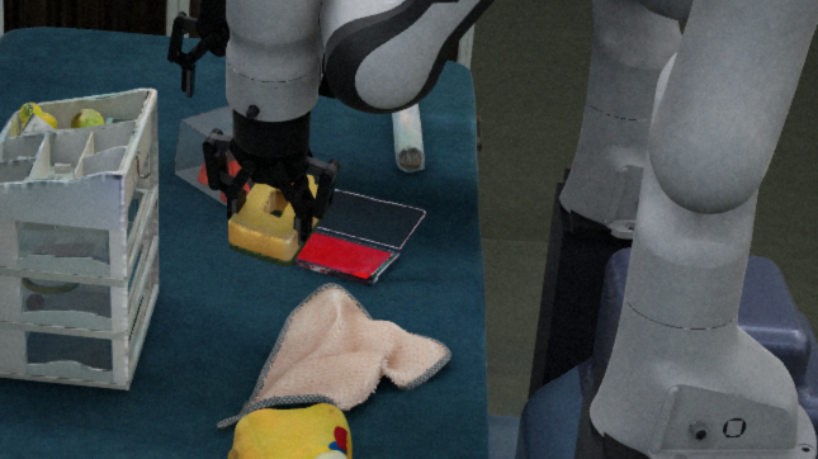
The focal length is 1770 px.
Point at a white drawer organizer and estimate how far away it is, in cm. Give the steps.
Pixel: (52, 327)
Endpoints: (62, 100), (62, 384)
Span in the image = 384 - 100 = 284 px
True span ≈ 30.6 cm
Depth = focal length * true span / span in the image = 1770 * 30.6 / 284 = 190.7 cm
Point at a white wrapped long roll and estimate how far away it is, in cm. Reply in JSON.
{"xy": [414, 148], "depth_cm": 228.8}
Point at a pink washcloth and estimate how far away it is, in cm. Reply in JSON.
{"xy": [400, 355], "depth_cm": 186.6}
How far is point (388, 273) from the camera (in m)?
2.054
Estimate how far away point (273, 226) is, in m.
1.769
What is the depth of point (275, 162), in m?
1.721
